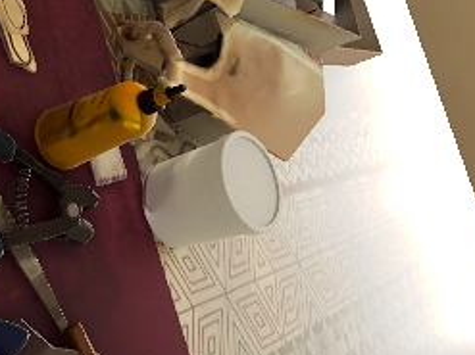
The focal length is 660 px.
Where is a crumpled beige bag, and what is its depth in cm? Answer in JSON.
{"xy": [220, 85], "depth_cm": 59.8}
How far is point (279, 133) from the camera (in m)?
0.658
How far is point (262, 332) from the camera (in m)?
0.629
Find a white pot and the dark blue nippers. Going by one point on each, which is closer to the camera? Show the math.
White pot: pixel (177, 204), depth ≈ 53.1 cm
Dark blue nippers: pixel (64, 221), depth ≈ 46.9 cm
Comparison: 46.9 < 53.1
Answer: dark blue nippers
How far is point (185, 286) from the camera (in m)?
0.569
